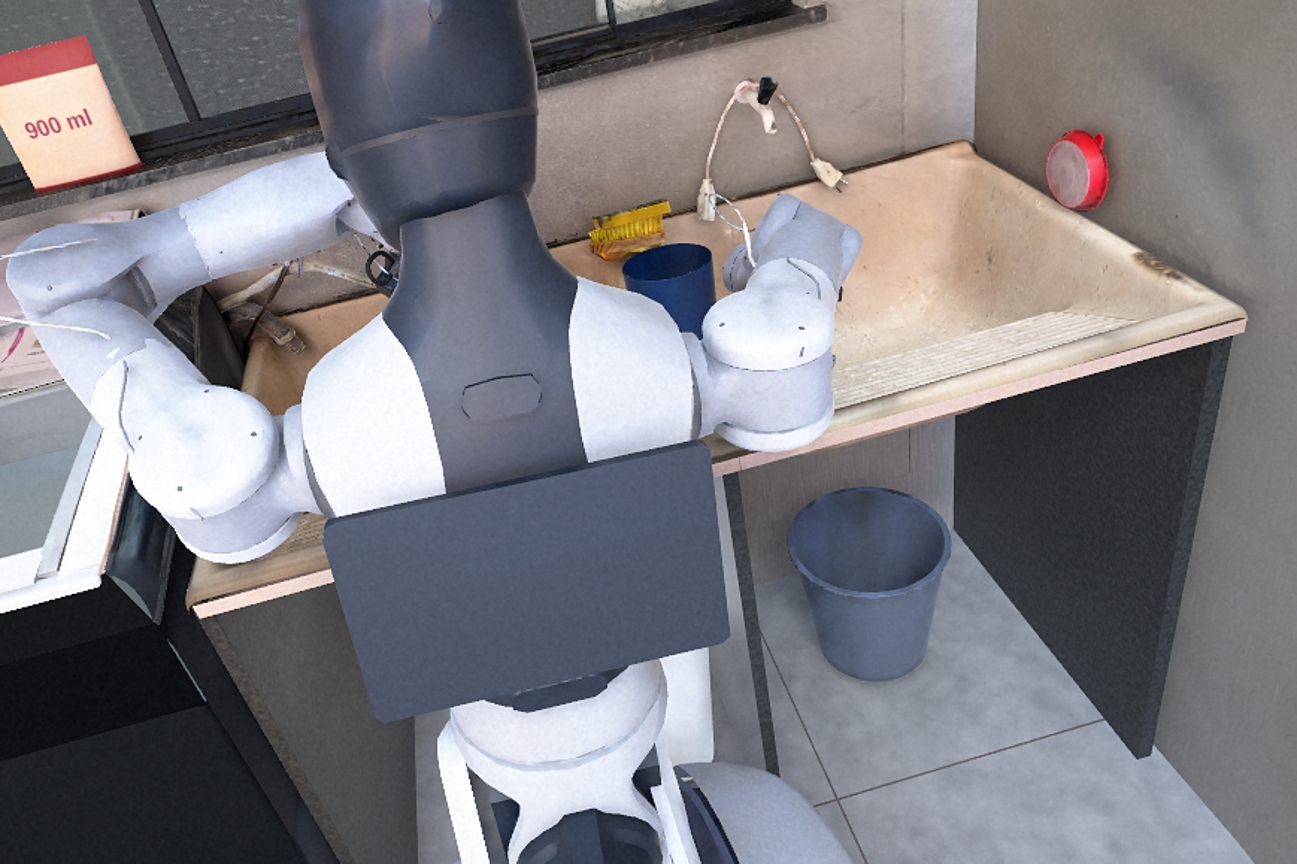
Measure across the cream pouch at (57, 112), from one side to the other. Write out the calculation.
Actual size ~ 16.0 cm
Edges: (6, 135), (108, 90)
Size in pixels = sqrt((108 - 6)**2 + (135 - 90)**2) = 111 px
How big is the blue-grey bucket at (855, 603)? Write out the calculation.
Actual size ~ 36.0 cm
Edges: (838, 669), (882, 488)
Size in pixels = sqrt((882 - 838)**2 + (669 - 488)**2) = 186 px
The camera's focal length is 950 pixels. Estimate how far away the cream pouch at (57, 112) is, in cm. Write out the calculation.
Depth = focal length * actual size / size in pixels = 950 * 16.0 / 111 = 136.9 cm
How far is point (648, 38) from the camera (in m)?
1.497
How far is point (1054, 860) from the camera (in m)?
1.477
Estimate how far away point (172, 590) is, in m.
1.049
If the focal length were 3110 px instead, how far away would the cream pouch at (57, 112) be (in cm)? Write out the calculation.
Depth = focal length * actual size / size in pixels = 3110 * 16.0 / 111 = 448.3 cm
